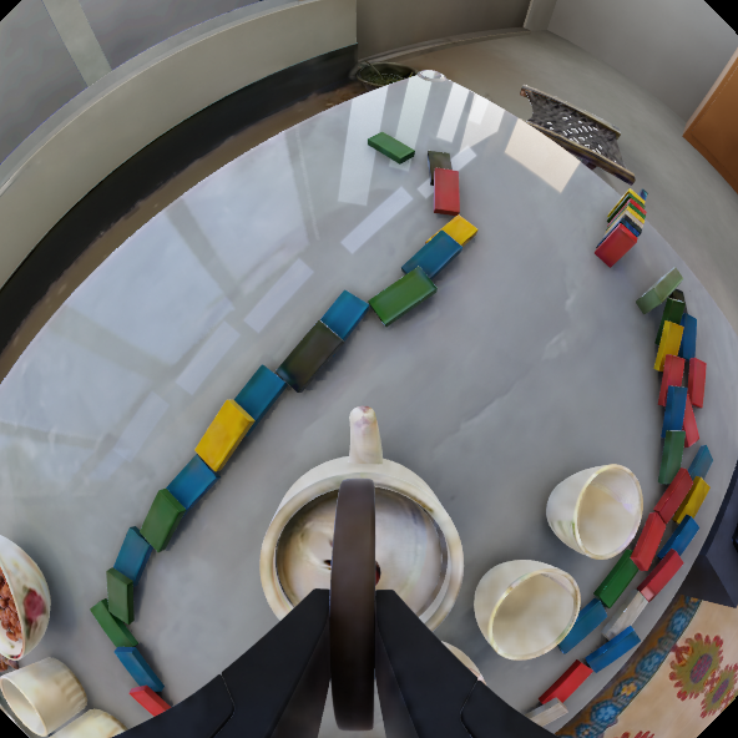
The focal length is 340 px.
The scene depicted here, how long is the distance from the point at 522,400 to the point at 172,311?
27.0cm

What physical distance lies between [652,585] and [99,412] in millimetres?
465

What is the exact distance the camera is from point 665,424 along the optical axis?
21.1 cm

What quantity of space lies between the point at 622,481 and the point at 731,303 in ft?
4.867

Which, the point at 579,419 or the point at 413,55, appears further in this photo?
the point at 413,55

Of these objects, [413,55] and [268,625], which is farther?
[413,55]

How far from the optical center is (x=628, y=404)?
0.223 metres

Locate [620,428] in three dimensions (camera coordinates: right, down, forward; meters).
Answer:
(0.197, 0.047, 0.217)

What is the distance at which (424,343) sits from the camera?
0.764 ft

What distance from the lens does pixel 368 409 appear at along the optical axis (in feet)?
0.480

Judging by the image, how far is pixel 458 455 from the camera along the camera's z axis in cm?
21.2

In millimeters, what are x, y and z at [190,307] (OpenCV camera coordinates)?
(-138, -47, 238)

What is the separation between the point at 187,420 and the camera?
215 mm

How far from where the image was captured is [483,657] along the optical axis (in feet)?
0.562

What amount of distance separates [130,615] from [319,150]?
43.4 centimetres

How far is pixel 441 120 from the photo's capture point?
0.308 metres

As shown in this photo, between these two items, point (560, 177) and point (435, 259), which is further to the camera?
point (560, 177)
